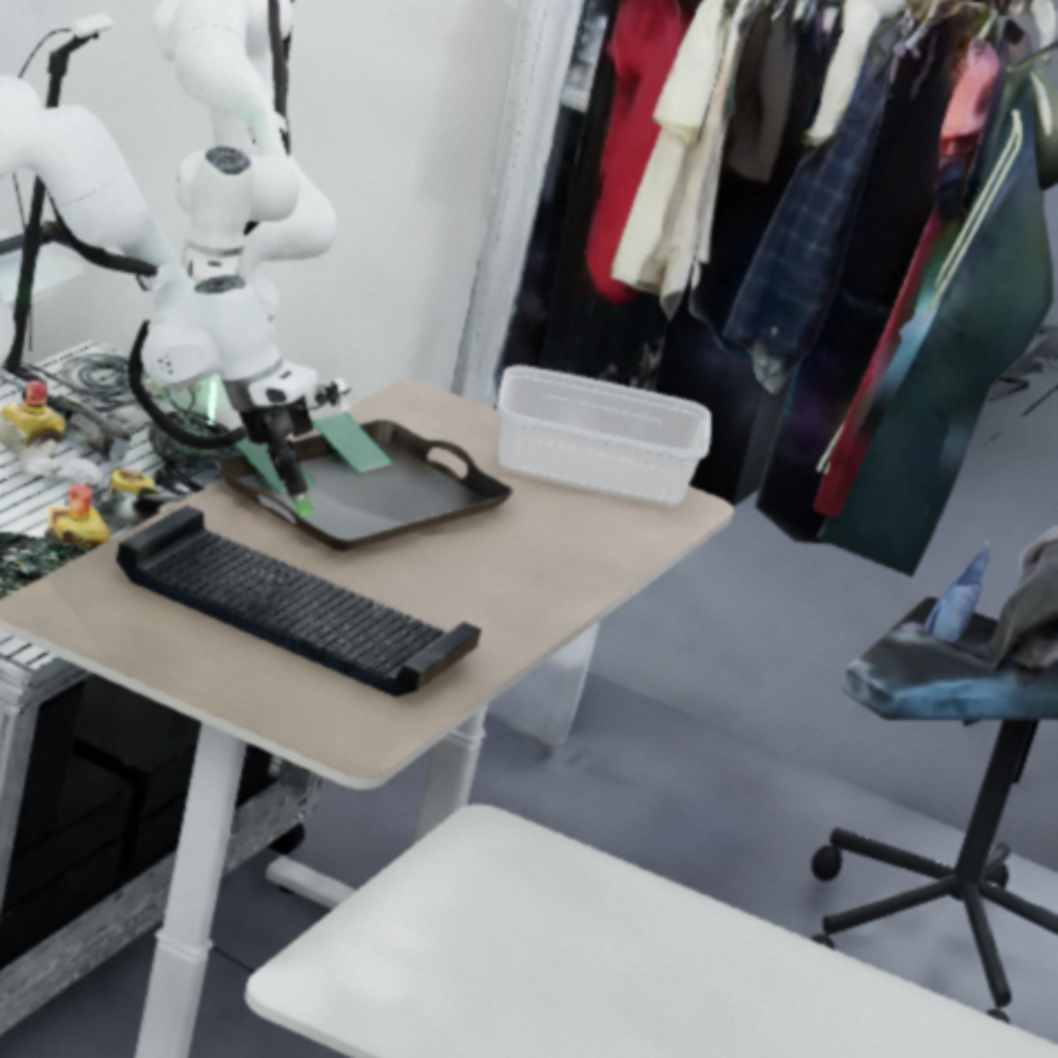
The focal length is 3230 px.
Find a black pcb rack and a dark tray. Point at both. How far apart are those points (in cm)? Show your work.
Black pcb rack: at (403, 647), depth ≈ 437.9 cm
Dark tray: at (352, 508), depth ≈ 477.9 cm
Offset in the image plane ≈ 21.8 cm
Depth offset = 477.9 - 437.9 = 40.0 cm
Straight-line distance = √(offset in the image plane² + depth offset²) = √(21.8² + 40.0²) = 45.6 cm
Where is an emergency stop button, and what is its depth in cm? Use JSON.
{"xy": [34, 430], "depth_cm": 504.1}
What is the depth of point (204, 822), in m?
4.440
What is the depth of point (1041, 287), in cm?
571.5
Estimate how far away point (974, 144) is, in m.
5.721
